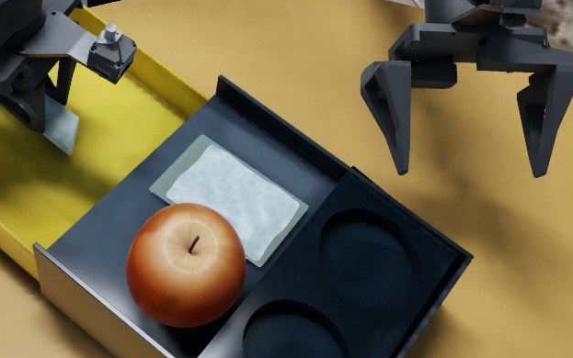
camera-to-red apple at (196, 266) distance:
0.53 m.
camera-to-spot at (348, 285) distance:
0.61 m.
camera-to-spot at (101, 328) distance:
0.59 m.
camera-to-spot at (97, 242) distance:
0.60 m.
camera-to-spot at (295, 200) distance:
0.64 m.
